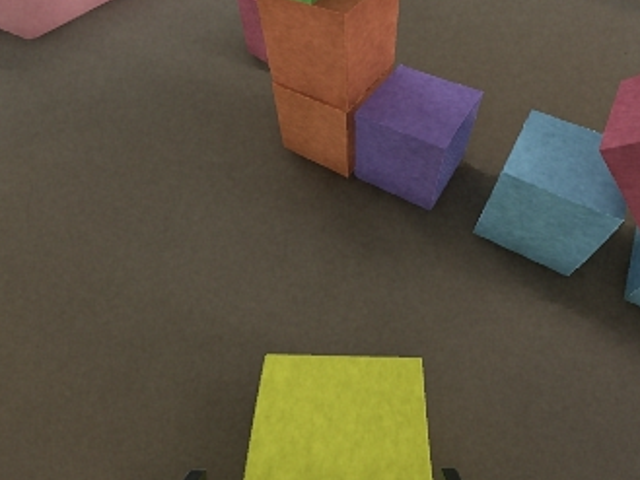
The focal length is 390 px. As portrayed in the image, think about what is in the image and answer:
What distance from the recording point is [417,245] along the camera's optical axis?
0.825 feet

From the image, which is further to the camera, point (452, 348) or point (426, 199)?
point (426, 199)

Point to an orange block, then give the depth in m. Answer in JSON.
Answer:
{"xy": [341, 32], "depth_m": 0.192}

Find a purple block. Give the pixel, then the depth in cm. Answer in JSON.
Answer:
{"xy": [391, 125], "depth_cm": 22.5}

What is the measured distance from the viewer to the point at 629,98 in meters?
0.171

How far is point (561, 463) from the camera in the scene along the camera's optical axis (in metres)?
0.186

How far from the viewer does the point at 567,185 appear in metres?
0.191

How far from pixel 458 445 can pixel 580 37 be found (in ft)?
1.345

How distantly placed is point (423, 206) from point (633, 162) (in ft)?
0.415

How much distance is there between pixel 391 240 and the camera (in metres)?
0.255

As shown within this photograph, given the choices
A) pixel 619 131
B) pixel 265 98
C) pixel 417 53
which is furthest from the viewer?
pixel 417 53

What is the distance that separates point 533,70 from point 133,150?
14.44 inches

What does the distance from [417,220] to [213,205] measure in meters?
0.145

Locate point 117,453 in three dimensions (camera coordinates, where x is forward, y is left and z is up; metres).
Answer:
(0.208, 0.094, -0.099)

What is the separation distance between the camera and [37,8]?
1.338 feet

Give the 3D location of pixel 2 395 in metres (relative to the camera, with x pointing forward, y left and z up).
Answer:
(0.228, 0.162, -0.077)

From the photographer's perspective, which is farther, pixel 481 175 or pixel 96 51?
pixel 96 51

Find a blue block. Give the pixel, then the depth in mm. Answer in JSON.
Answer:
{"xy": [530, 205], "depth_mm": 204}

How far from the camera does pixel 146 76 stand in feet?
1.220

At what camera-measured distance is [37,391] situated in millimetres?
227
